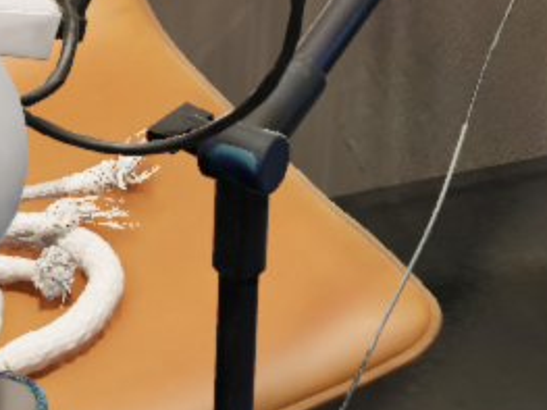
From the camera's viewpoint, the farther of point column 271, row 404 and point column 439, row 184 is point column 439, row 184.
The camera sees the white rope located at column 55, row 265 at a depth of 8.8 feet.
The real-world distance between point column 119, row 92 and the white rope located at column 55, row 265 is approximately 0.6 feet.
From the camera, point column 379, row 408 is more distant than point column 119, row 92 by 3.4 feet.
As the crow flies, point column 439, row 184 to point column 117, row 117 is 4.4 feet.
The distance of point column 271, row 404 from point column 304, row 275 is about 0.3 feet.
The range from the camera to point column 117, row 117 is 9.3 feet.
